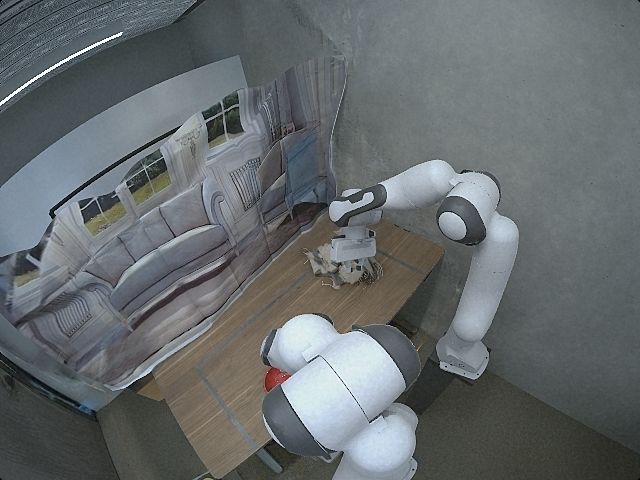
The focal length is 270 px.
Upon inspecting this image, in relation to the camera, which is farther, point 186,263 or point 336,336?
point 186,263

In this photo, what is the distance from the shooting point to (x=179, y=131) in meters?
0.81

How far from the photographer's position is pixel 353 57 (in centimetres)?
107.4

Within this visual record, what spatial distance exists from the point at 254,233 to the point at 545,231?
127.4 cm

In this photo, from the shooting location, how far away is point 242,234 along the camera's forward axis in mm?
1156

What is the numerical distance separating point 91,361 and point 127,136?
1.28m

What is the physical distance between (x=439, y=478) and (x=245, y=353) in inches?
55.67

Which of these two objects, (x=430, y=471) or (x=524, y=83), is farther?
(x=430, y=471)

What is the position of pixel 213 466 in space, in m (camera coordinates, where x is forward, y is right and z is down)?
(0.714, -0.392, 0.833)

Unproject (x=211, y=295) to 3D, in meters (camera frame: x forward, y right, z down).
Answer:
(1.144, -0.484, 0.248)

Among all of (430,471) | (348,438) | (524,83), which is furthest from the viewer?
(430,471)

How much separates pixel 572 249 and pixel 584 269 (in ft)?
0.38

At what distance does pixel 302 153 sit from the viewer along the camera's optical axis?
1.30 meters

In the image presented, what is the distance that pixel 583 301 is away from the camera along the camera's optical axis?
0.82 m

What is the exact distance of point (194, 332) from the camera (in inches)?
45.15

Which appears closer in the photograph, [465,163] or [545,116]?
[545,116]

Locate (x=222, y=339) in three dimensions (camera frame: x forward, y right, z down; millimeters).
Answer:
(1137, -442, 451)

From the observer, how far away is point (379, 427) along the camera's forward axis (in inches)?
11.07

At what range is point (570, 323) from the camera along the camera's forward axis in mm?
910

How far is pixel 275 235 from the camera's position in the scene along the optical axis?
1.36 metres

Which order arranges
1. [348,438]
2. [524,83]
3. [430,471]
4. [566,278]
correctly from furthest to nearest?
[430,471], [566,278], [524,83], [348,438]

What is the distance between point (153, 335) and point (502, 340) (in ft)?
6.19

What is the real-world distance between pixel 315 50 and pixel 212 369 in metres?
1.60
